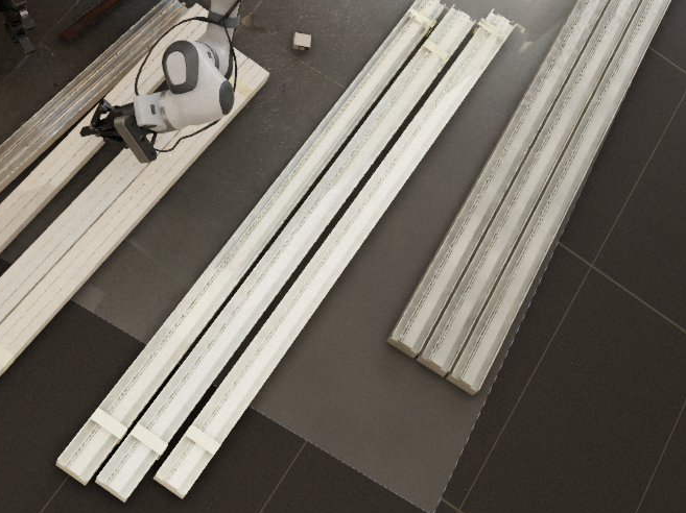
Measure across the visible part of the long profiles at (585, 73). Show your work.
Physical size ≈ 24.4 cm
Edges: (547, 52), (624, 95)
Apparent size = √((624 − 547)² + (95 − 52)²) = 88 px
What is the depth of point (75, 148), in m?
2.61
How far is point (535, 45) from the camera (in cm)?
319.7
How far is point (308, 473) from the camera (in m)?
2.48
